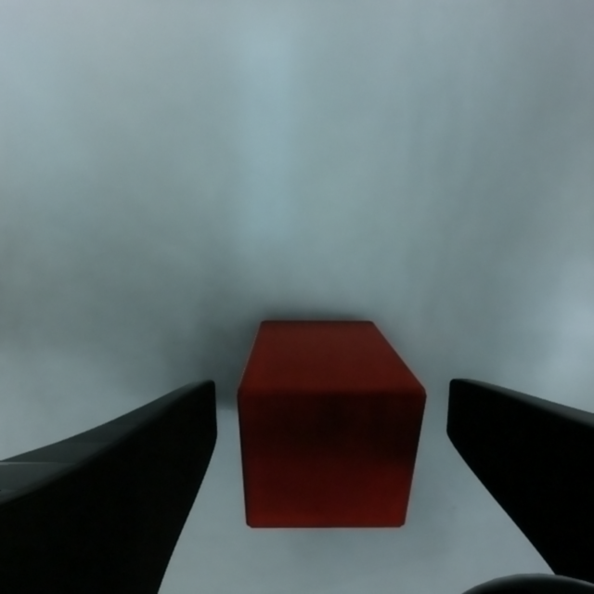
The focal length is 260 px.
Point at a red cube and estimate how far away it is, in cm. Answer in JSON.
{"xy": [321, 411], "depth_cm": 6.7}
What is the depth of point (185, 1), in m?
0.08
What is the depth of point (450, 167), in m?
0.10
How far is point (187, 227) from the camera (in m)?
0.10
